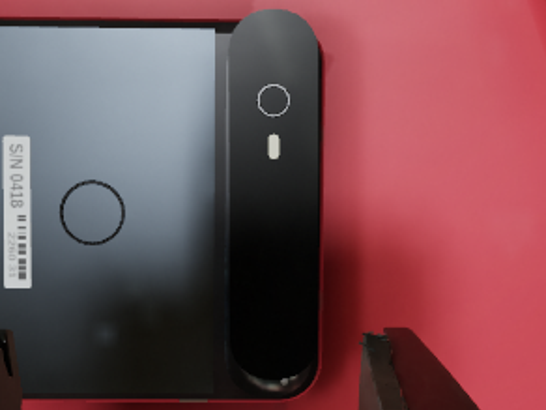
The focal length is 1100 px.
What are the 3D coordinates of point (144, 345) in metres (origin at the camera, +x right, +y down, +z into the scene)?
(-0.026, 0.028, 0.219)

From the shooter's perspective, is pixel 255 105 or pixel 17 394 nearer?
pixel 17 394

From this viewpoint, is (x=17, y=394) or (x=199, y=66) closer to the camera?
(x=17, y=394)

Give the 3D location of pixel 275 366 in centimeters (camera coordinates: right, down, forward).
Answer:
(0.1, 3.2, 21.8)

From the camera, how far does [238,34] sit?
21.4 cm

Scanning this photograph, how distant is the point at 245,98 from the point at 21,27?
46mm

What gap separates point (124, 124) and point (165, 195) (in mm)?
16

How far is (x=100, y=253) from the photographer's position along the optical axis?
0.22m

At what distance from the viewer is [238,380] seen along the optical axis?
0.721 feet

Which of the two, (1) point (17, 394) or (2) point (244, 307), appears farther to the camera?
(2) point (244, 307)

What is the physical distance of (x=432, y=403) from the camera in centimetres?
8.6

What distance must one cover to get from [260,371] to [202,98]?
2.18 inches

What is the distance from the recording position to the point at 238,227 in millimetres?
217

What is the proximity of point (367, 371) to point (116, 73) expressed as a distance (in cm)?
13.2

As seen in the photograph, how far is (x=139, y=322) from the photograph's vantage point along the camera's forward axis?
21.9cm

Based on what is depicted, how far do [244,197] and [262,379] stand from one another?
0.119ft

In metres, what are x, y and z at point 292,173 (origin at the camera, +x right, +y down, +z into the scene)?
(0.004, -0.006, 0.216)

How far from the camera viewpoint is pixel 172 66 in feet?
0.71

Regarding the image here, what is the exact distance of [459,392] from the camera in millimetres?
89

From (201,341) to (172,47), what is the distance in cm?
5.8

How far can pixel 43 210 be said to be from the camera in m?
0.22
